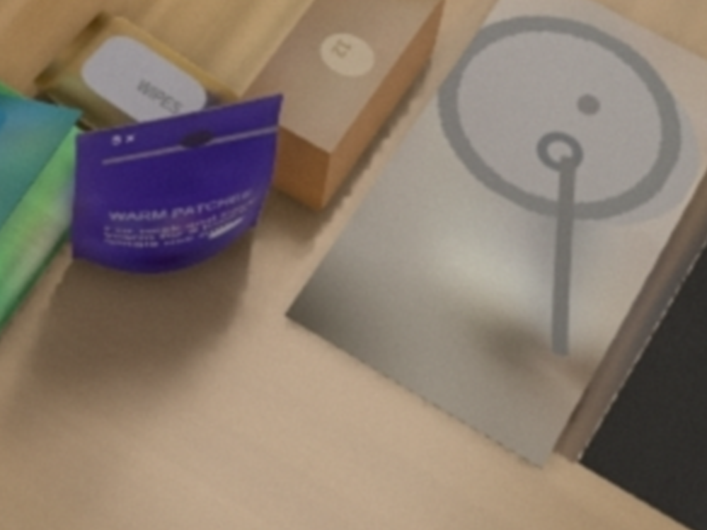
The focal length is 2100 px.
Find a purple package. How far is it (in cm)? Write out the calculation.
Location: (161, 194)
Endpoints: (72, 212), (273, 173)
Apparent size = sqrt((273 - 72)^2 + (212 - 173)^2) = 205 px
True size: about 11.8 cm
Distance from the camera = focal length * true size / apparent size = 2100 * 11.8 / 205 = 120.9 cm
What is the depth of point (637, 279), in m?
1.303
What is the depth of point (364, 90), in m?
1.274
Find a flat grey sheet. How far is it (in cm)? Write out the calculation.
Location: (524, 315)
Endpoints: (407, 134), (646, 276)
Apparent size = sqrt((646 - 407)^2 + (276 - 134)^2) = 278 px
True size: about 17.5 cm
Distance from the camera = focal length * true size / apparent size = 2100 * 17.5 / 278 = 132.2 cm
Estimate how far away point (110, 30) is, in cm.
133.6
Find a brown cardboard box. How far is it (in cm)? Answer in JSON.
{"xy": [354, 47], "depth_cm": 129.0}
